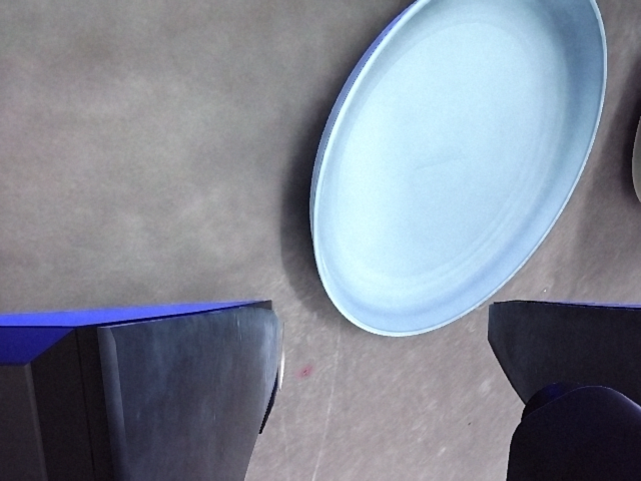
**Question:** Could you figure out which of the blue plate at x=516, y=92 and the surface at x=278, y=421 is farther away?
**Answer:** the surface at x=278, y=421

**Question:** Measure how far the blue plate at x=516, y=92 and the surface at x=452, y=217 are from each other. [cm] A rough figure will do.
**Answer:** 8 cm

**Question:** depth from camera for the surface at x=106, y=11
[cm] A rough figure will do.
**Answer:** 13 cm

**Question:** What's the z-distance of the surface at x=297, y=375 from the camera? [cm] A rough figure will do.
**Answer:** 26 cm

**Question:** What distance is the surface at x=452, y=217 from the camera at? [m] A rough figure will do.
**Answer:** 0.26 m

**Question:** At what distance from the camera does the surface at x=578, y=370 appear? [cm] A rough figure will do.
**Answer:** 7 cm

